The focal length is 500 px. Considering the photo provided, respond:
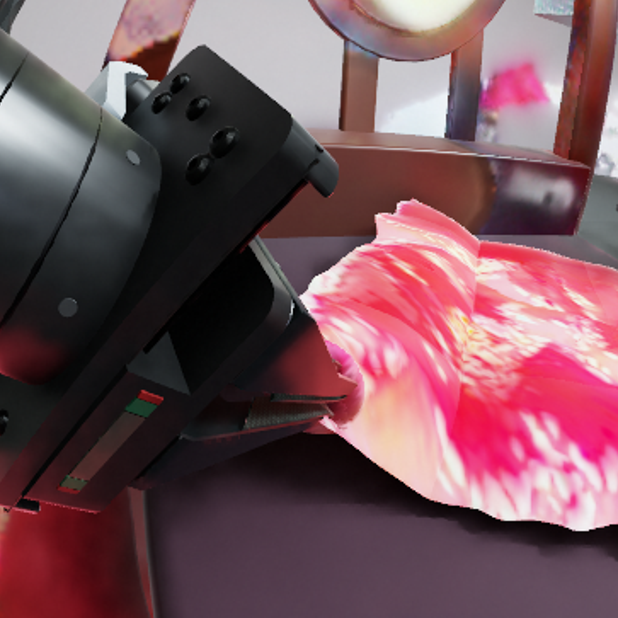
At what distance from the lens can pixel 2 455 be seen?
0.09 metres

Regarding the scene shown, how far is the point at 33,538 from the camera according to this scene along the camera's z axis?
32.1 cm

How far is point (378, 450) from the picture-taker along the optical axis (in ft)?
0.53

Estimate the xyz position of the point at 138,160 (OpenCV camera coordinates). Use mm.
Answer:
(-31, -26, 83)

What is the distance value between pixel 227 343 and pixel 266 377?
13 mm

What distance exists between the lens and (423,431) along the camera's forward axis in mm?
174

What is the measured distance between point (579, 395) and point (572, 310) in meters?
0.08

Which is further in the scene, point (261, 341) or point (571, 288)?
point (571, 288)

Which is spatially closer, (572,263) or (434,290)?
(434,290)

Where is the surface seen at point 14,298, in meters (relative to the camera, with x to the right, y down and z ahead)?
(-0.045, -0.001, 0.068)

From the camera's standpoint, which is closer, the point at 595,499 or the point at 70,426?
the point at 70,426

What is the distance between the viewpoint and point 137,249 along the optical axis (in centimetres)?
8.0

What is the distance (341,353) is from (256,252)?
0.218 feet

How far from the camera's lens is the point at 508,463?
16.8 cm

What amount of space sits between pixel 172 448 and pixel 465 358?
6.26 inches

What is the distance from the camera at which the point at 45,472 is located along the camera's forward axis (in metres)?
0.09

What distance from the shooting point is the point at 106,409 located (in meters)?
0.08

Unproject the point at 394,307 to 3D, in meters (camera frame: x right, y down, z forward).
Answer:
(0.038, -0.001, 0.222)

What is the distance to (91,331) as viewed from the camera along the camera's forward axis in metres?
0.08

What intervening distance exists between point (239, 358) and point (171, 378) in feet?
0.04

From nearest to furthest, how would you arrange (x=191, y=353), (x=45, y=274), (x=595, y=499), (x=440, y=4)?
1. (x=45, y=274)
2. (x=191, y=353)
3. (x=595, y=499)
4. (x=440, y=4)

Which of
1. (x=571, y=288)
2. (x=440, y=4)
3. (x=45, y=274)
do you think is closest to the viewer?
(x=45, y=274)

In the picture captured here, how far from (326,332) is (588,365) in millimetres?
131
